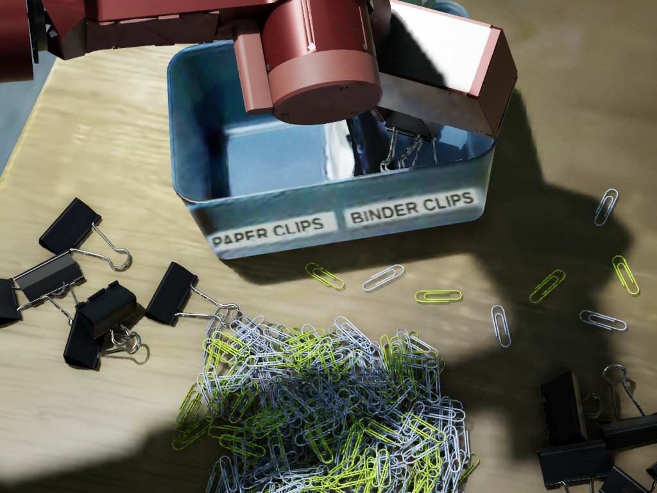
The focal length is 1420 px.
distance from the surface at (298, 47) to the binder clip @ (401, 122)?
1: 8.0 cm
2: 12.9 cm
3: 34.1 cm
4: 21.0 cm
3
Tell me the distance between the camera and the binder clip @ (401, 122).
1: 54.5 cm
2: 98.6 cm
2
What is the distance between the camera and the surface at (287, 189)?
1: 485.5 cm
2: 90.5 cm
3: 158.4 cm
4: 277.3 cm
2
